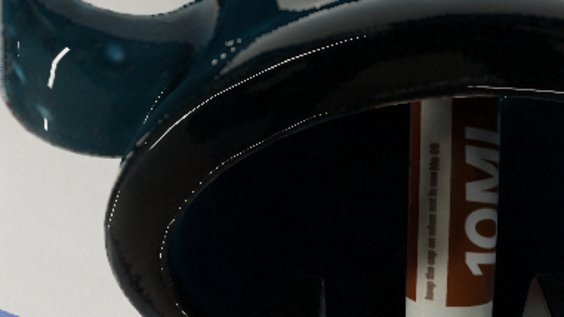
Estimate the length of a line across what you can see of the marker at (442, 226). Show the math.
Physical size ≈ 1.7 cm
Opposite edges: (407, 225), (497, 228)
Apparent size = √((497 - 407)² + (228 - 225)²) = 90 px
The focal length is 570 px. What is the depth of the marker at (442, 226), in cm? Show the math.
Depth = focal length × physical size / apparent size = 570 × 1.7 / 90 = 10.8 cm
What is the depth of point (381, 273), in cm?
13.6
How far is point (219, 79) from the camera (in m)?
0.051
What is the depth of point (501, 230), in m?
0.137
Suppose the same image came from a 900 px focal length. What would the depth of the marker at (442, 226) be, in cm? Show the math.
Depth = focal length × physical size / apparent size = 900 × 1.7 / 90 = 17.0 cm
